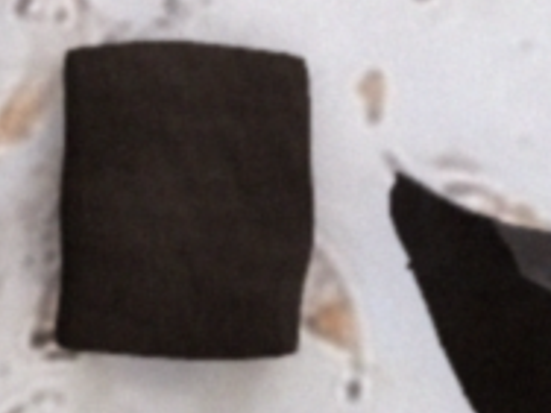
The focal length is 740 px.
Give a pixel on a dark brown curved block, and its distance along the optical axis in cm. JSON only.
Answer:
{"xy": [230, 174], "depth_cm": 13.1}

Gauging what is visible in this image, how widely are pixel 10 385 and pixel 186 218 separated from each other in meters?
0.05

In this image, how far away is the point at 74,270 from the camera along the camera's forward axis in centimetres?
12.9

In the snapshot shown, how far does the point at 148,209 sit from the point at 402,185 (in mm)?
43

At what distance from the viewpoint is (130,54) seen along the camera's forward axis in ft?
0.43

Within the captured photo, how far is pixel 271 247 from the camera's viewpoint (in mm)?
132

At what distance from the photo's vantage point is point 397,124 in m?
0.15

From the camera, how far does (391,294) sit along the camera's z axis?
0.478 ft

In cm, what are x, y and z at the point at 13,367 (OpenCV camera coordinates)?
(-4.9, 3.0, 13.3)

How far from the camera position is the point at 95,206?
0.13 m

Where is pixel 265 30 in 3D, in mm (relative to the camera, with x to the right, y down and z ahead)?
(-2, -34, 142)

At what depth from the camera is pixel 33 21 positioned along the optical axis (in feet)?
0.44

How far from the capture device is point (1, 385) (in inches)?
5.24
